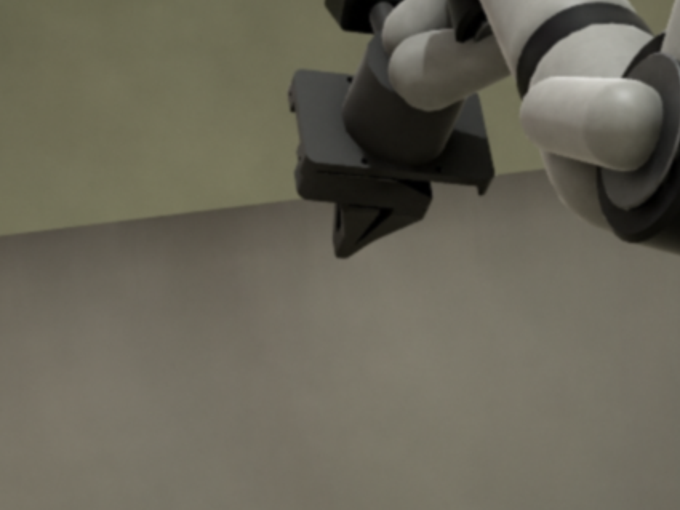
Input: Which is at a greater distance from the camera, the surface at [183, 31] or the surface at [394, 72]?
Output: surface at [183, 31]
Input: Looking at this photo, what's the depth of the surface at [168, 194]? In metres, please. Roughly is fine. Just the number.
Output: 2.3
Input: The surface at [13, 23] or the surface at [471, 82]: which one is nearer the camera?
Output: surface at [471, 82]
